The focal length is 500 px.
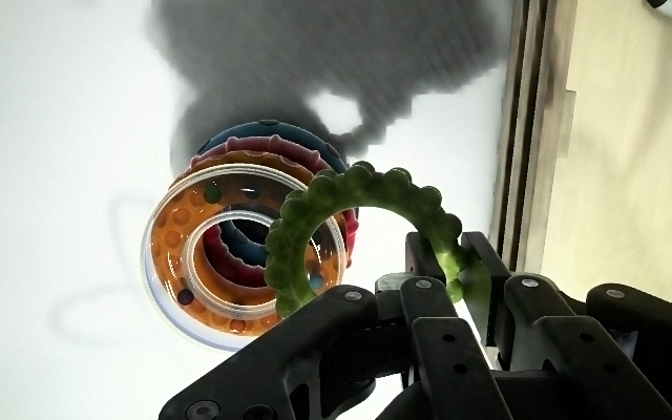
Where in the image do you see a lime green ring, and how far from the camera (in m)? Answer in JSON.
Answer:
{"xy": [362, 185], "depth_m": 0.152}

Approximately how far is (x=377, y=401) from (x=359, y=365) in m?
0.234

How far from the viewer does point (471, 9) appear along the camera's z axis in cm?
25.9

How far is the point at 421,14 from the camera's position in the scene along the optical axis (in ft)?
0.850

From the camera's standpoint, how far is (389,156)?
28.3 cm

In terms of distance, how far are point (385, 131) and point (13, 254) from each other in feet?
0.759

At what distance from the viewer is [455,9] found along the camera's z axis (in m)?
0.259

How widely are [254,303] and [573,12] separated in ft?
0.613

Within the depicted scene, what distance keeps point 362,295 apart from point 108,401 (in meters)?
0.282

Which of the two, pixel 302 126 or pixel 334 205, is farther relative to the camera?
pixel 302 126

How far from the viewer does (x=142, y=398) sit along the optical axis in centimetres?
33.1

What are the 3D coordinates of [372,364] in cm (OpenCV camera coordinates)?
(0.9, 3.8, 12.2)

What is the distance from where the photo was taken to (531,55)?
0.235m

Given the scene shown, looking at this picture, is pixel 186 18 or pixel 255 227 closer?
pixel 186 18

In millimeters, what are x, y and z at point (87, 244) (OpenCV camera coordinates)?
(-147, 20, 296)

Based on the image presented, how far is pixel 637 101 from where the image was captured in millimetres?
272

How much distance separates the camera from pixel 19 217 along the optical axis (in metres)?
0.290

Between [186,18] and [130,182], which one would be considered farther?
[130,182]
